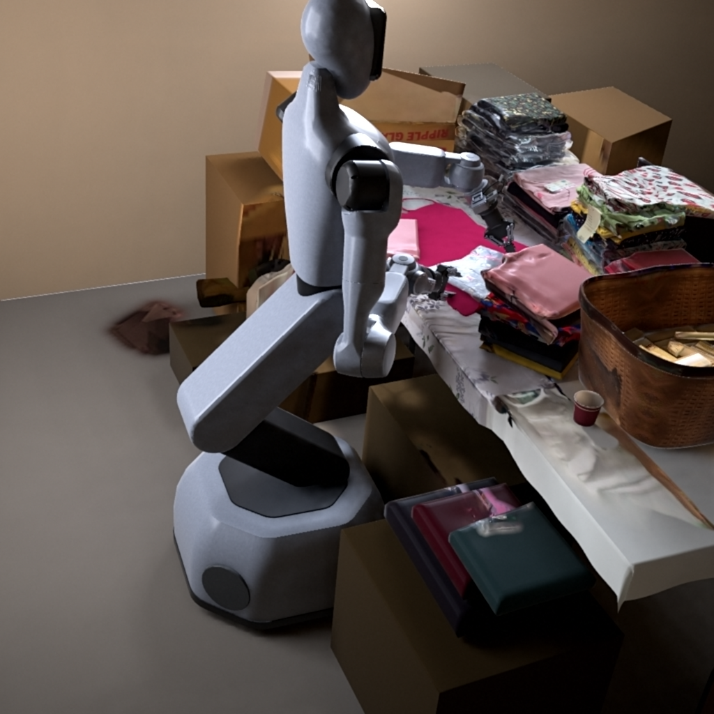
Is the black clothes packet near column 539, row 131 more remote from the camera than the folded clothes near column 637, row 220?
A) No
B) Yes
B
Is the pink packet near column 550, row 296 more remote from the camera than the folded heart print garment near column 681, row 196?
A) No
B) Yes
A
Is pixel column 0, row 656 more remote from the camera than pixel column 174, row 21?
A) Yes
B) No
B
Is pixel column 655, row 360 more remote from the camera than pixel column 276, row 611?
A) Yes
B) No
B
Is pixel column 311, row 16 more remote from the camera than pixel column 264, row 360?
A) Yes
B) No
B
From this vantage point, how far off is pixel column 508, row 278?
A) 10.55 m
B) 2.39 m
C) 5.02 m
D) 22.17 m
B
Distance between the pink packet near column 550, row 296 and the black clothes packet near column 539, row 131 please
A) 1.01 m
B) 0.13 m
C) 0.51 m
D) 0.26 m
A
